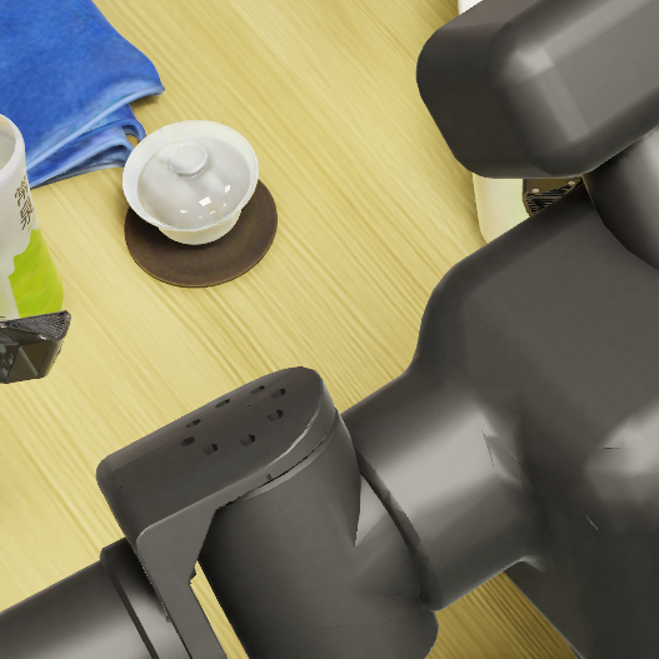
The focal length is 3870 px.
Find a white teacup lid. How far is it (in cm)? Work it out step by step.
Location: (210, 169)
Opposite edges: (137, 181), (250, 181)
Size in pixels = 250 - 137 = 113 px
Actual size ≈ 7.2 cm
Distance from the camera = focal length × actual size / size in pixels = 3870 × 7.2 / 113 = 246.6 cm
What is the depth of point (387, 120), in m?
2.55
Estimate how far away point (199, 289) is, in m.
2.50
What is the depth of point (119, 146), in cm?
256.5
